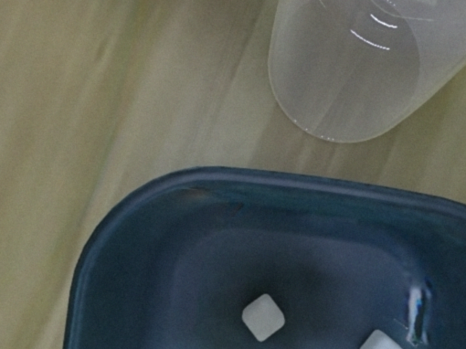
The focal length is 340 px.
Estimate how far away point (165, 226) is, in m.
0.155
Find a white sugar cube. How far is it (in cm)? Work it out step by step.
Pixel: (261, 312)
Endpoints: (252, 302), (273, 331)
Size in pixels = sqrt((273 - 252)^2 + (331 - 302)^2) = 36 px
Actual size: about 1.7 cm
Distance from the camera = focal length * actual size / size in pixels = 340 * 1.7 / 36 = 16.1 cm
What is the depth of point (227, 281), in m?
0.176
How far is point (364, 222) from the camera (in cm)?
16.8
